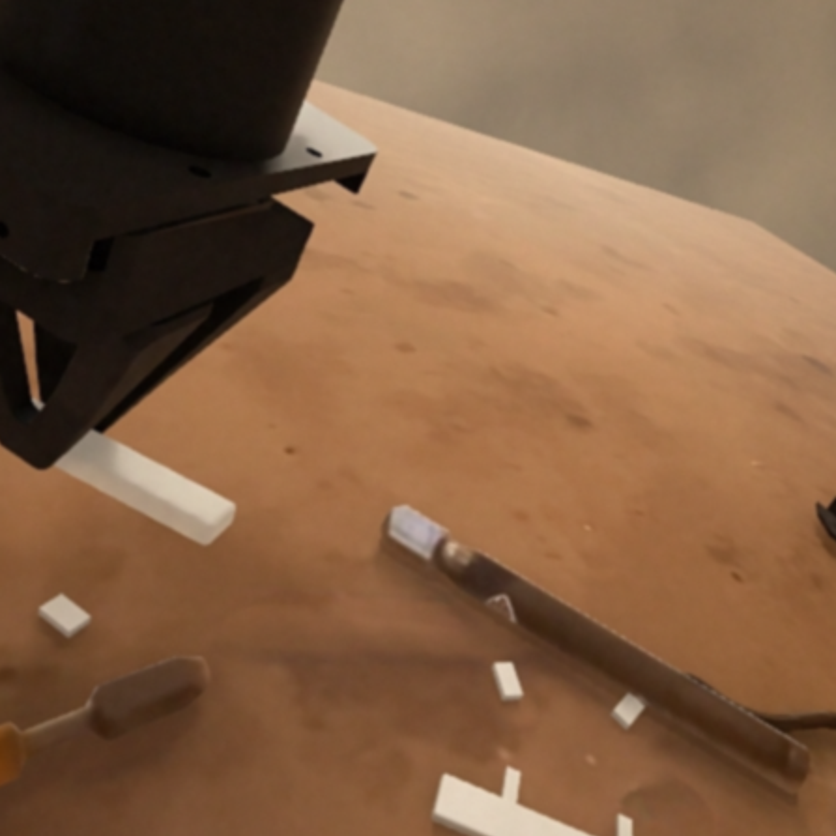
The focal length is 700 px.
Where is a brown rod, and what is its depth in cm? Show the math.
Pixel: (773, 763)
Opposite edges: (384, 520), (805, 775)
Span in pixels = √((805 - 384)² + (775 - 520)²) = 492 px
Real span ≈ 16.3 cm
Depth = focal length × real span / span in pixels = 700 × 16.3 / 492 = 23.2 cm
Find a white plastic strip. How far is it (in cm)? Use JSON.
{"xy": [133, 479], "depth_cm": 17.4}
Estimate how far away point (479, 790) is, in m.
0.191
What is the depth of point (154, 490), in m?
0.173
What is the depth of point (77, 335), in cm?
11.2
